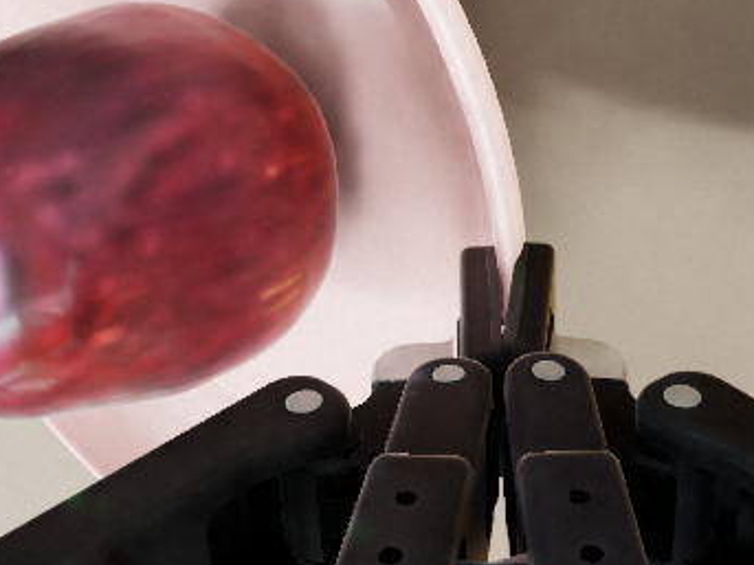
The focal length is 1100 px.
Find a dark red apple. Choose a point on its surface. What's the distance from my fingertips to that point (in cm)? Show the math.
Where the fingertips would meet: pixel (504, 289), depth ≈ 19.7 cm
Dark red apple: pixel (216, 220), depth ≈ 19.4 cm
Ahead = object depth - fingertip depth = 19.4 - 19.7 = -0.3 cm
Right of the fingertips ≈ -5.1 cm
Down from the fingertips ≈ -1.2 cm
Straight-line distance = √(ahead² + right² + down²) = √((-0.3)² + (-5.1)² + (-1.2)²) = 5.2 cm
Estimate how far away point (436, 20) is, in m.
0.174
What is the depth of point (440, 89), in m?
0.211
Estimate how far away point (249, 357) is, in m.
0.212
